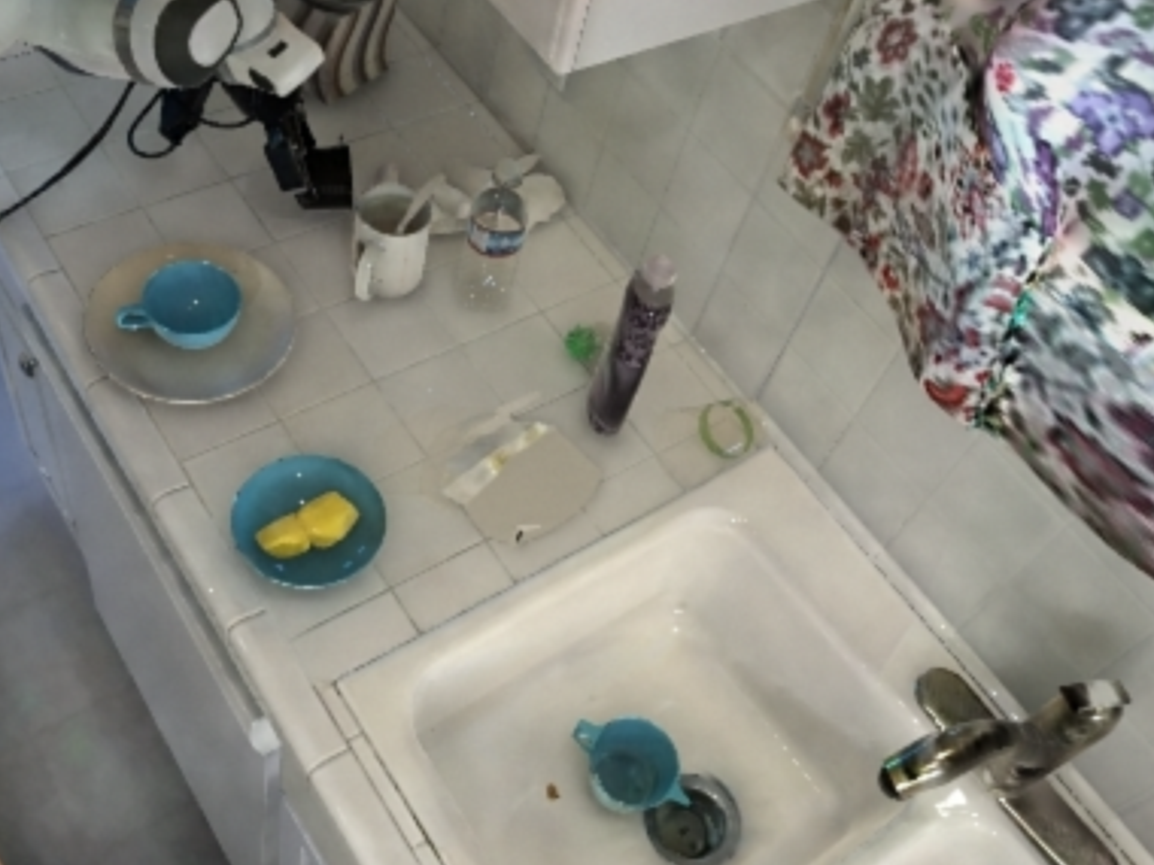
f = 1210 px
Compared to 0.038 metres, is the water bottle at (487, 292) wider?

yep

distance from camera to the water bottle at (487, 292)? Report lengths in meters. Roughly is fine.

1.4 metres

What's the depth of the white flowered mug at (378, 274) in this frame? Report lengths in meters. Roughly is fine.

1.3 metres

